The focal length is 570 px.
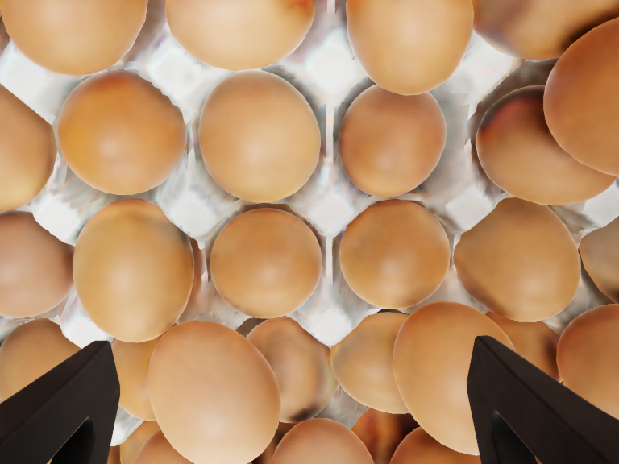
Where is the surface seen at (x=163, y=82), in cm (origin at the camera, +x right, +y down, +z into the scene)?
(-4.6, -4.7, 18.1)

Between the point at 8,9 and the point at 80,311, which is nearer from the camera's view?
the point at 8,9

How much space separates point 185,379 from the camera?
18.9 centimetres

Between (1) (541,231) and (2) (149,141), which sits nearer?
(2) (149,141)

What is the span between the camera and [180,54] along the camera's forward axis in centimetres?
17.8

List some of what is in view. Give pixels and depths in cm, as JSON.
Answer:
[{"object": "brown egg", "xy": [267, 126], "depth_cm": 18.5}]

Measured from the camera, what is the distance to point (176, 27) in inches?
6.34

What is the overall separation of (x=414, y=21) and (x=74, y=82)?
0.368ft

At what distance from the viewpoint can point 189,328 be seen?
20.2cm

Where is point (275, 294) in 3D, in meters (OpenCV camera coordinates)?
(-0.012, 0.022, 0.206)

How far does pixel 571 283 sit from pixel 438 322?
52 millimetres

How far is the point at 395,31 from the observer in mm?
159

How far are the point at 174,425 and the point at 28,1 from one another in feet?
0.439

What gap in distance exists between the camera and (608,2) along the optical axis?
15.4 centimetres

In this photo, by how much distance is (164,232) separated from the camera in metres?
0.203

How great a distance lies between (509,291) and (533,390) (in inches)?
4.85

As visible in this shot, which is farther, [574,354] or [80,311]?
[80,311]

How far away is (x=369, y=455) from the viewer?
22.5cm
